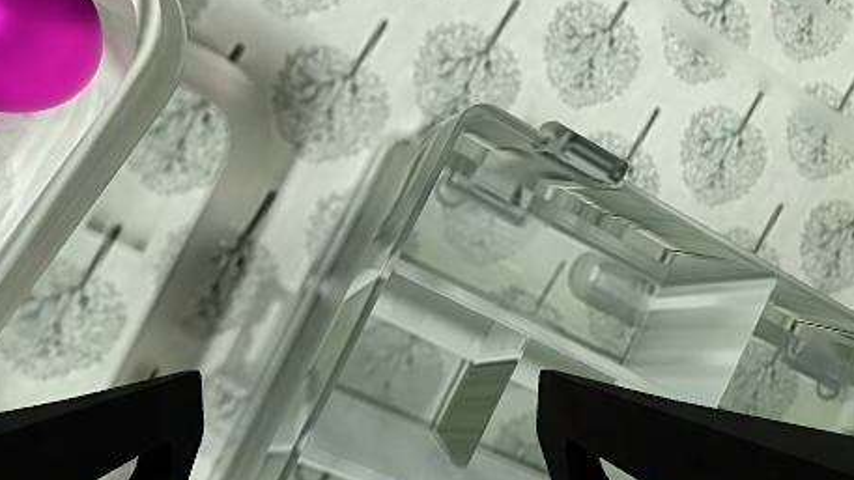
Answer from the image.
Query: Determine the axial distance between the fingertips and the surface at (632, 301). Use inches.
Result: Around 5.3 inches.
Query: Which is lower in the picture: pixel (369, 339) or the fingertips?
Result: The fingertips.
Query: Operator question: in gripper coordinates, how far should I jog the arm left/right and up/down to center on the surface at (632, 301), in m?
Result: 0.127 meters to the right, then 0.030 meters down.
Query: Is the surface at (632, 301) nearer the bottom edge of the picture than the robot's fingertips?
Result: No.
